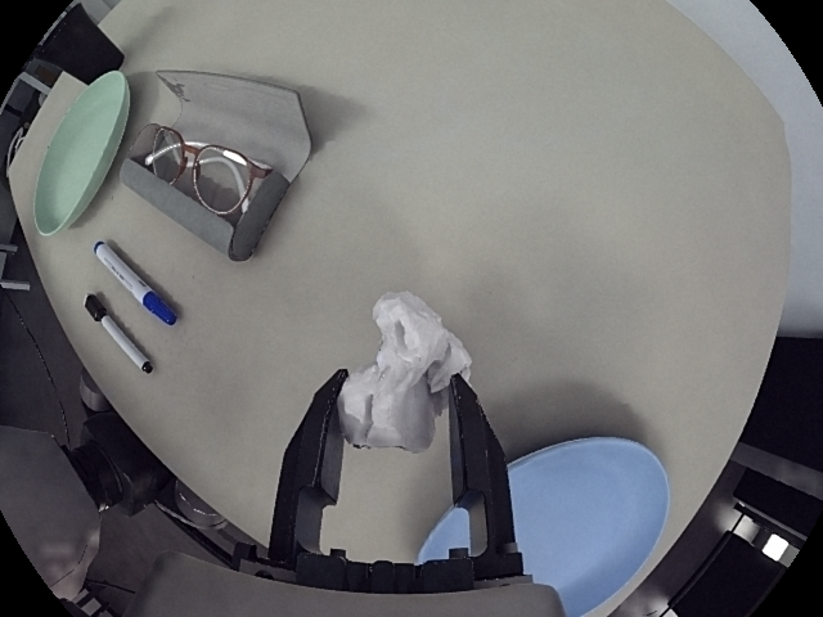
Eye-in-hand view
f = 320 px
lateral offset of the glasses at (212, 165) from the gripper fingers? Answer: Left by 4.9 in.
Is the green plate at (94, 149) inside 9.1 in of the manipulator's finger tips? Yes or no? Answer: No.
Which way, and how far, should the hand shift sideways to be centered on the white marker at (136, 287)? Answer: Left by 7.8 in.
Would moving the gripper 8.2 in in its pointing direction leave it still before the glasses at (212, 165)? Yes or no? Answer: No.
